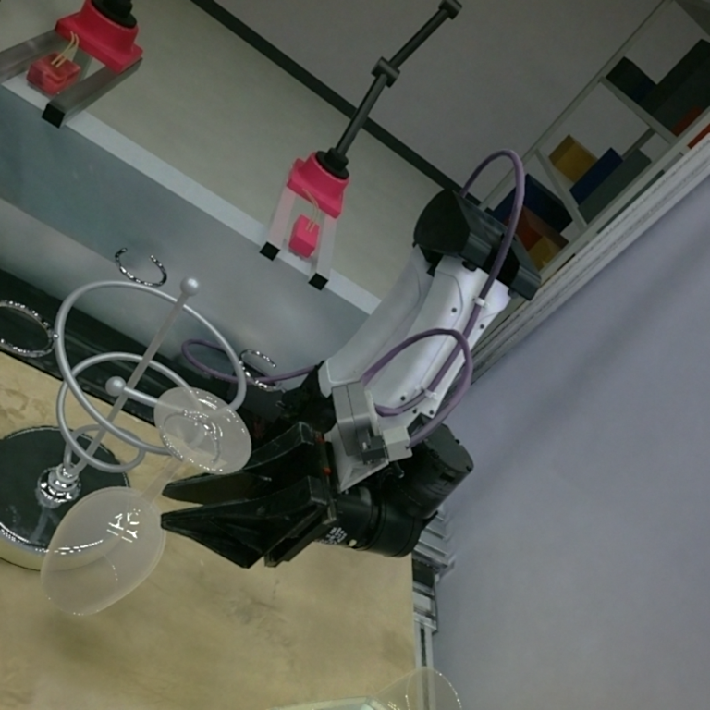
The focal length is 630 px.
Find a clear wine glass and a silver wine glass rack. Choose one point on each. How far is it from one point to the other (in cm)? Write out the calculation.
Clear wine glass: at (206, 434), depth ≈ 42.2 cm
Silver wine glass rack: at (31, 474), depth ≈ 58.4 cm
Offset across the image ≈ 20.9 cm
Depth offset = 58.4 - 42.2 = 16.2 cm
Distance = √(offset across the image² + depth offset²) = √(20.9² + 16.2²) = 26.4 cm
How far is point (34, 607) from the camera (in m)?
0.531
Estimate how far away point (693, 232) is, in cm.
81.0
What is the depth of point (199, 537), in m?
0.479
